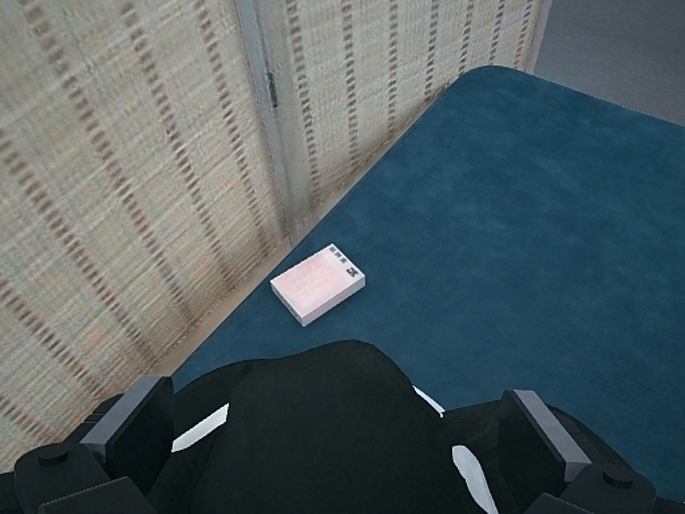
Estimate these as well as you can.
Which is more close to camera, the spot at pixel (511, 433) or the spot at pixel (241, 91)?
the spot at pixel (511, 433)
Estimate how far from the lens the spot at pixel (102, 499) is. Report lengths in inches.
approximately 3.1 inches
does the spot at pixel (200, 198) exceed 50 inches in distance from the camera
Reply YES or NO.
NO
